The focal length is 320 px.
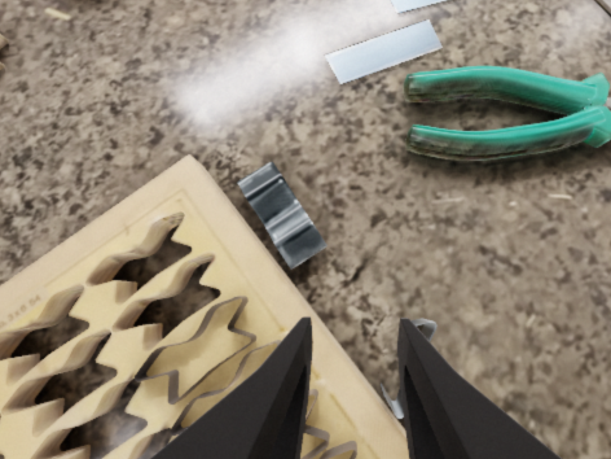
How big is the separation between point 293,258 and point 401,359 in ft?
0.298

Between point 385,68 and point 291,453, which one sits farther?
point 385,68

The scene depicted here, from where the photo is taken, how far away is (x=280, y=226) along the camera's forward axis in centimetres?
18.4

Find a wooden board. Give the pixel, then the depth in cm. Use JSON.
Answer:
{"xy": [31, 437], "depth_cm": 17.1}

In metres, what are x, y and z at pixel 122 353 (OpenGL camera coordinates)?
(-0.089, -0.062, -0.173)

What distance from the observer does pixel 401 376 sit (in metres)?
0.097

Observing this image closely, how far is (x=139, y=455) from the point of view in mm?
172

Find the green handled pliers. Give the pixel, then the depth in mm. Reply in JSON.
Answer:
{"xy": [609, 117], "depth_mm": 160}

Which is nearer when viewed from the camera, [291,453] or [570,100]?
[291,453]

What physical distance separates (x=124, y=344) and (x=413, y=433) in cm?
14.9

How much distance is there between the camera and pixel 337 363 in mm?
156

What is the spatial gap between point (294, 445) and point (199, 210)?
0.426 feet

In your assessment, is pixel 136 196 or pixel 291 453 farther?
pixel 136 196

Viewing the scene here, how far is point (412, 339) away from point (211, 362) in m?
0.115

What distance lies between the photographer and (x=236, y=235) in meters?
0.178

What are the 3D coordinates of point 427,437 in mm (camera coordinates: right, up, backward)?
(34, -56, -83)

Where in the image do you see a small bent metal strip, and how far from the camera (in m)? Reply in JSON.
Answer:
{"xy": [278, 223], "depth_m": 0.185}

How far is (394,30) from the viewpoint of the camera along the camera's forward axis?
209mm

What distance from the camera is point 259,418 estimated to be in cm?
5.9

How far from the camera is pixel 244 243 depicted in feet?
0.578
